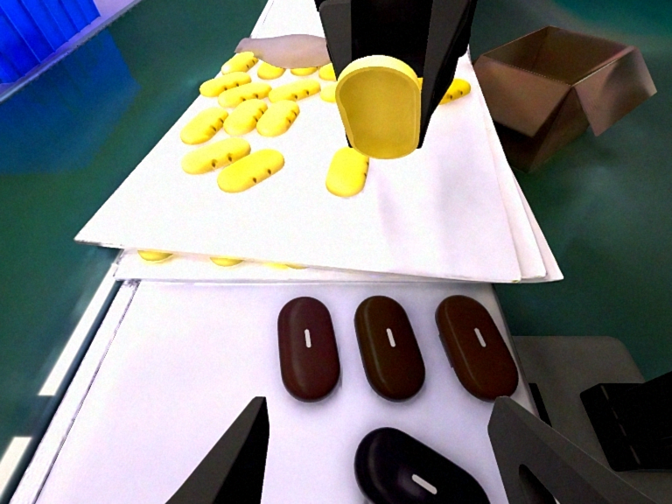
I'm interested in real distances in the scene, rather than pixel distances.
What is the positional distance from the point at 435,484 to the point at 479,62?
5.741ft

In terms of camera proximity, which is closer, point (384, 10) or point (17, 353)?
point (384, 10)

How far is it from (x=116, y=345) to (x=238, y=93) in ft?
1.183

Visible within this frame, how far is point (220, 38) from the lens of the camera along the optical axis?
2.357ft

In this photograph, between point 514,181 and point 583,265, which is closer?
point 514,181

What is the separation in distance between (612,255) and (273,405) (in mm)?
1538

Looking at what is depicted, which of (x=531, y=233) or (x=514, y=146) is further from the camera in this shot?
(x=514, y=146)

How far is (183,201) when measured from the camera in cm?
33.3

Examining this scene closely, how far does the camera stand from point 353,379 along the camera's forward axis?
0.241 m

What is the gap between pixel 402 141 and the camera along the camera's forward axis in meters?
0.206

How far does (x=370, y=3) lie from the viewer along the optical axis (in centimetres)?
18.9

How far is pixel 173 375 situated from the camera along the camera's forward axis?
0.248 m

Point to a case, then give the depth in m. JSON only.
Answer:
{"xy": [386, 318], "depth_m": 0.254}

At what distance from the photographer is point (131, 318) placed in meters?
0.281

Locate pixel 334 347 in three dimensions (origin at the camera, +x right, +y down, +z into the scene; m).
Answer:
(-0.001, 0.074, 0.245)

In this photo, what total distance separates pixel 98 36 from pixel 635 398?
1402 mm

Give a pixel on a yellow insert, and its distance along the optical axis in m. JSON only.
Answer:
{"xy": [386, 118], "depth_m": 0.188}

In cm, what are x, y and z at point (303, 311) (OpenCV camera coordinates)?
(-2.7, 4.9, 26.0)

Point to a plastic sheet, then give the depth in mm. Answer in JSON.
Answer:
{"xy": [290, 46], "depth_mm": 551}

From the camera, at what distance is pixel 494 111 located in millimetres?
1432

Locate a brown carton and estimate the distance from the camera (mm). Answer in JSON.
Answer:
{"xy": [526, 99], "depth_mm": 1356}
